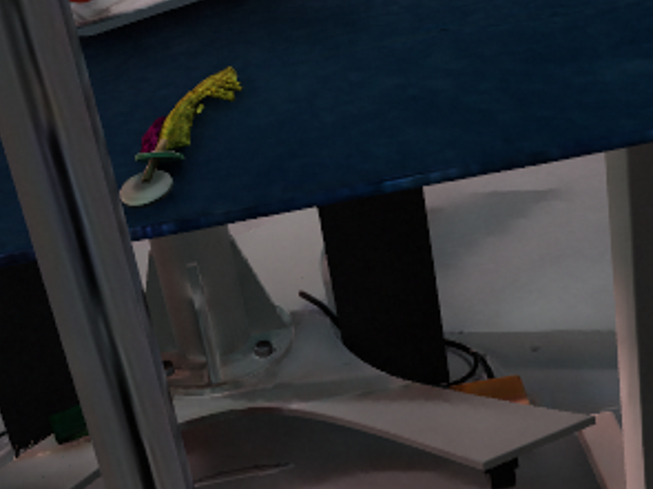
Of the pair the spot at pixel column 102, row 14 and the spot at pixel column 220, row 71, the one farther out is the spot at pixel column 102, row 14.
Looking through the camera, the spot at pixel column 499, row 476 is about 168 cm away.
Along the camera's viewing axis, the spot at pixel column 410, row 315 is 185 cm out.
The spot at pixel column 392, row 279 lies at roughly 182 cm from the camera.
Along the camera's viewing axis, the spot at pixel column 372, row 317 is 185 cm out.
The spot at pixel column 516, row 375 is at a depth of 186 cm.
